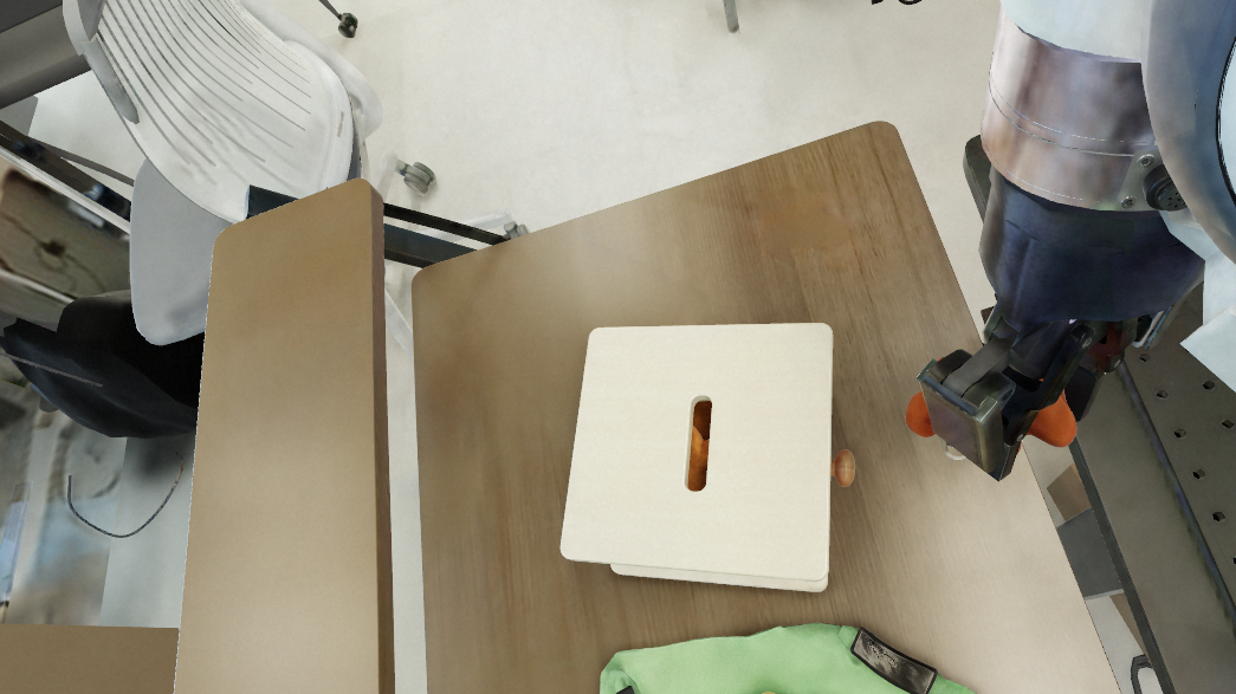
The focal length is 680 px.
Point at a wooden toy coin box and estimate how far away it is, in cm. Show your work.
Pixel: (642, 407)
Endpoints: (575, 435), (855, 460)
Size in pixels = √((855 - 575)² + (460 - 435)²) = 281 px
True size ≈ 17.1 cm
Depth = focal length × true size / size in pixels = 680 × 17.1 / 281 = 41.4 cm
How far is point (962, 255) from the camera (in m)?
1.237
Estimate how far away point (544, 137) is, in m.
1.604
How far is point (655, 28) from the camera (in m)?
1.622
